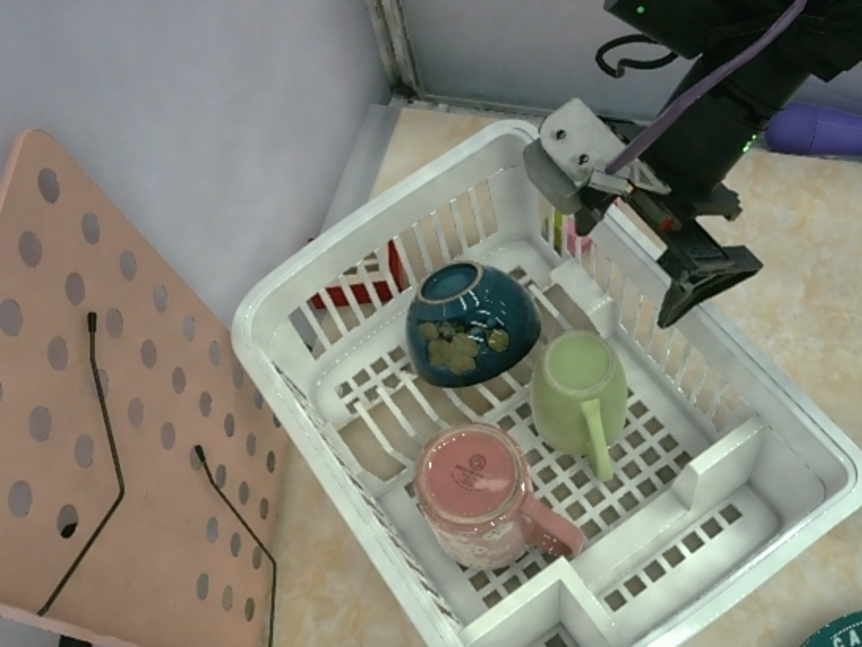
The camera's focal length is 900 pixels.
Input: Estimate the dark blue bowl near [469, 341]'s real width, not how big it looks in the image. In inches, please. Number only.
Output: 4.6
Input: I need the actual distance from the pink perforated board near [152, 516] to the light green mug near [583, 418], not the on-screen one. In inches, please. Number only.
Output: 13.1
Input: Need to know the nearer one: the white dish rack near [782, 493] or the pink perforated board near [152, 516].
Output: pink perforated board
